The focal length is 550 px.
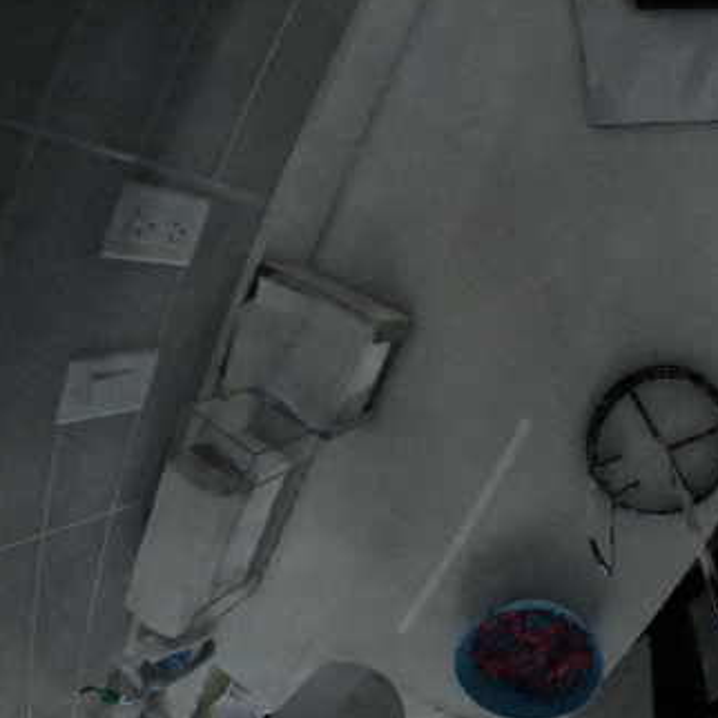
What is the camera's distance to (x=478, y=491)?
620 millimetres

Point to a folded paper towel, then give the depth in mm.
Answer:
(181, 547), 568 mm

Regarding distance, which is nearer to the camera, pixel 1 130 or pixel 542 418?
pixel 1 130

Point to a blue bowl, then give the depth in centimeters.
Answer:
(471, 681), 58.6 centimeters

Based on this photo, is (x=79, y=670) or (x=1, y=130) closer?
(x=1, y=130)

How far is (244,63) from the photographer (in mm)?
437

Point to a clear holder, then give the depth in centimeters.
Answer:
(270, 442), 59.6 centimeters

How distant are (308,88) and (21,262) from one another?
35.0cm

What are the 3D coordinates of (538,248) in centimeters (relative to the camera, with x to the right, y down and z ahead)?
(19.8, -11.9, 56.8)

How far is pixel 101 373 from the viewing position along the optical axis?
474 millimetres

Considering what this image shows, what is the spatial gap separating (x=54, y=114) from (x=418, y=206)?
42.0 cm

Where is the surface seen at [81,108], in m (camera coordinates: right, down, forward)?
(-0.202, -0.174, 0.327)

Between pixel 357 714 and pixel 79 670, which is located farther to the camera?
pixel 79 670

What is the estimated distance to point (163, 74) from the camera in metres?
0.372

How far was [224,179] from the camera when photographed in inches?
19.69

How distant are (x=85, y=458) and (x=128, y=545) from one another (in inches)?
8.01

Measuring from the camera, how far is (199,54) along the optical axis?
0.390 metres

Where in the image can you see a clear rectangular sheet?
(663, 52)

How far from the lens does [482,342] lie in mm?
604

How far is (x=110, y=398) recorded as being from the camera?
1.630 ft
